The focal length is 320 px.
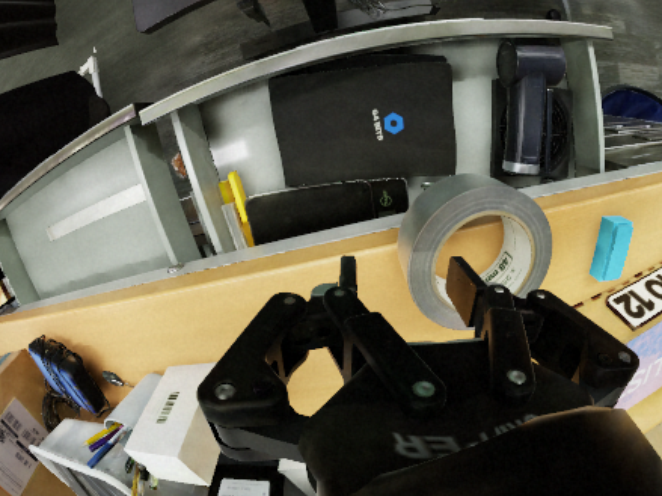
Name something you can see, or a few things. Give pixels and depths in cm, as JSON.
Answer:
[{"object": "grey tape roll", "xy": [533, 231], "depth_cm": 18.8}, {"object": "black case", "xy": [406, 100], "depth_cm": 30.6}, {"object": "cyan rectangular block", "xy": [616, 258], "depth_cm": 21.8}]

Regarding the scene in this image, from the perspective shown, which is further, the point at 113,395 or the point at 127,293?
the point at 113,395

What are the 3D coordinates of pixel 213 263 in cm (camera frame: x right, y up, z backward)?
(-12.6, -1.6, -32.2)

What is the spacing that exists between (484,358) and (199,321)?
27.9cm

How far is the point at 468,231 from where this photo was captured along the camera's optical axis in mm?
242

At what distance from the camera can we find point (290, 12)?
935 millimetres

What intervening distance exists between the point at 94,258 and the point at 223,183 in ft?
1.032

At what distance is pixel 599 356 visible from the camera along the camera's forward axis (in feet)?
0.230

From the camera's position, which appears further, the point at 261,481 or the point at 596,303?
the point at 261,481

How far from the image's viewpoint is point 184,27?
956mm

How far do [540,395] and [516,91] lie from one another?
1.117 ft

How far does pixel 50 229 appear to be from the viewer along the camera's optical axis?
437mm

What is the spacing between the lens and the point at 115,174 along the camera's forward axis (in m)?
0.394

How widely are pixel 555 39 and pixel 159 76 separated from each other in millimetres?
1336

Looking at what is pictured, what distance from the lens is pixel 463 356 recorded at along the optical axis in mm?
85

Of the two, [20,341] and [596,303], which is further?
[20,341]

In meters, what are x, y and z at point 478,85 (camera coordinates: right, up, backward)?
(0.179, 0.201, -0.322)

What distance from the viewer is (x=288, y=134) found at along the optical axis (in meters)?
0.338
